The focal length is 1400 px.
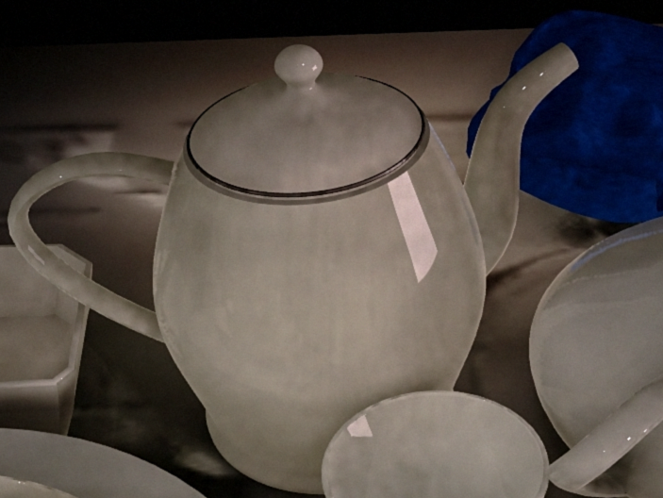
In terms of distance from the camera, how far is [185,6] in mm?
828

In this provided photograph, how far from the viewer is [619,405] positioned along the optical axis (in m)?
0.45

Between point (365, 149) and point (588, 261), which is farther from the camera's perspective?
point (588, 261)

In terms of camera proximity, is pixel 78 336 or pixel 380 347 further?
pixel 78 336

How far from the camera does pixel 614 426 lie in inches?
16.16

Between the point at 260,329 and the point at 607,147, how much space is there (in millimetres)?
256

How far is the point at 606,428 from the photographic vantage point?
41.2 centimetres

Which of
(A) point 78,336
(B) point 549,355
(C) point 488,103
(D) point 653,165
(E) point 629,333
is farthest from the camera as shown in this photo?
(C) point 488,103

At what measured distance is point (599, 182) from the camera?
638mm

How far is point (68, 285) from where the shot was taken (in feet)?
1.73

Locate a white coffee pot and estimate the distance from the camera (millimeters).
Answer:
[330,313], 466 millimeters

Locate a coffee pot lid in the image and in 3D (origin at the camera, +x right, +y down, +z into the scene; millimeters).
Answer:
(353, 133), at (7, -39, 468)

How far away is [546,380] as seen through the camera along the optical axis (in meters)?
0.48

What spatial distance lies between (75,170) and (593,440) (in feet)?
0.68

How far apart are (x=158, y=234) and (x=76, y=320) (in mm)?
74

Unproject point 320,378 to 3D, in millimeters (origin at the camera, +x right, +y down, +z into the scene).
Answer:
(-4, 44, 476)

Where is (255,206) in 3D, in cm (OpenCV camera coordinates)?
(-2.5, -1.4, 46.0)

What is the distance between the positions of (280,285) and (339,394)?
0.150 feet

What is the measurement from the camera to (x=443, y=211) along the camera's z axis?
1.575 feet
